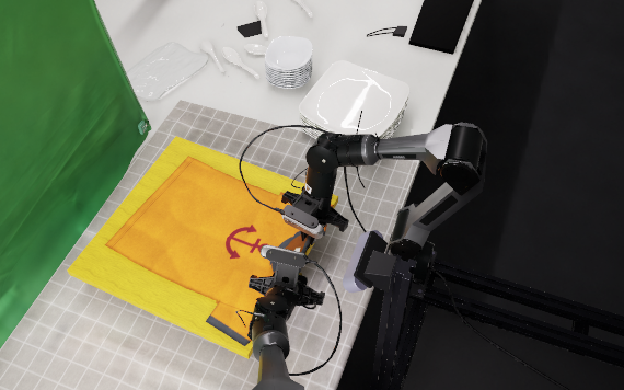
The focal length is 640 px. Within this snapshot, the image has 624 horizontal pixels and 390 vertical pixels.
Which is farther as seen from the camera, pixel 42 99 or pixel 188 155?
pixel 188 155

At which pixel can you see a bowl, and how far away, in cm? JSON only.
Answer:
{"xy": [298, 50], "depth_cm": 176.3}

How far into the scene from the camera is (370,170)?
5.243ft

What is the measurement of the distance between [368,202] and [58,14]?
781 millimetres

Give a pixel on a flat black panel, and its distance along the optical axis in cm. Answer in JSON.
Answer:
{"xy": [447, 22], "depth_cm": 191.7}

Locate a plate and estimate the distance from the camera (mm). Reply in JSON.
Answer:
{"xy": [330, 106], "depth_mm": 1647}

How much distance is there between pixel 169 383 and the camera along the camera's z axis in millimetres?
1278

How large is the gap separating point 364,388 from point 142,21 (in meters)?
1.330

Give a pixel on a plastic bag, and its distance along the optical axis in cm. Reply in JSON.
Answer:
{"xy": [169, 70], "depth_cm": 180.9}

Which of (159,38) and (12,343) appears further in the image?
(159,38)

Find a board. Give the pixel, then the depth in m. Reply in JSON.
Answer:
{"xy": [130, 286], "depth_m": 1.318}

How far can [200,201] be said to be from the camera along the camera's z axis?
1.441 meters

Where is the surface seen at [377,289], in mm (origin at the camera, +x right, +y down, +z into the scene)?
(227, 329, 2242)

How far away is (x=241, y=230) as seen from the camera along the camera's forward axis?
54.74 inches

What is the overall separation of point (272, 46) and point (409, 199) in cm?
96.4

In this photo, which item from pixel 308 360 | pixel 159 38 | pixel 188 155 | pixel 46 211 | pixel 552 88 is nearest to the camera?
pixel 308 360

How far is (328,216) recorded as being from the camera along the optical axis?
1.281 meters

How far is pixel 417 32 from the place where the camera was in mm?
1892

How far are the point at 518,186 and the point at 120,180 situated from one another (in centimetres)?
156.3

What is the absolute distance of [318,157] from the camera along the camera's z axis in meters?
1.173

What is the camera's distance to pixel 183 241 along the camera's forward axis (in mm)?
1376

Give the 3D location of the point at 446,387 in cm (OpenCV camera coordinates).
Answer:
(27.2, 38.9, 130.6)

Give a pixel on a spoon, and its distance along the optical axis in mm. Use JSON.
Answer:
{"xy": [233, 58], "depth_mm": 1855}
